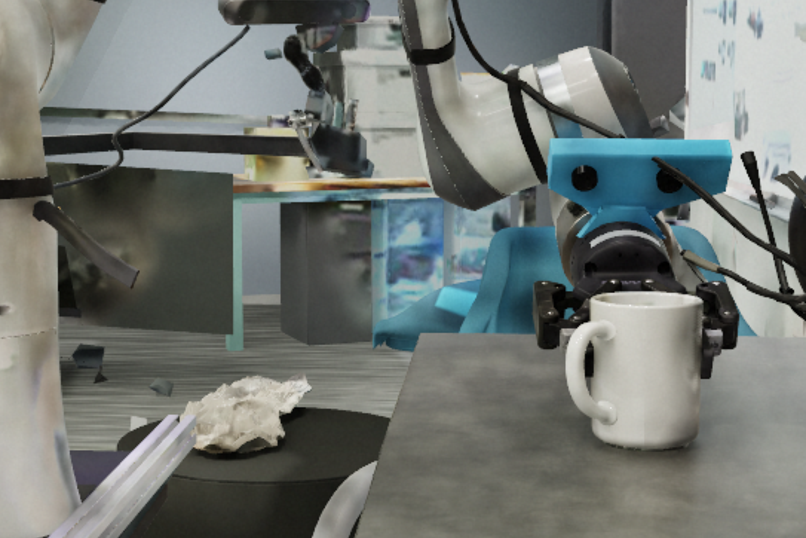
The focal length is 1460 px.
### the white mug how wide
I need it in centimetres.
9 cm.

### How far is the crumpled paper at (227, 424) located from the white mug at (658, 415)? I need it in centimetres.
197 cm.

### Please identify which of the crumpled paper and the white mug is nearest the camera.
The white mug.

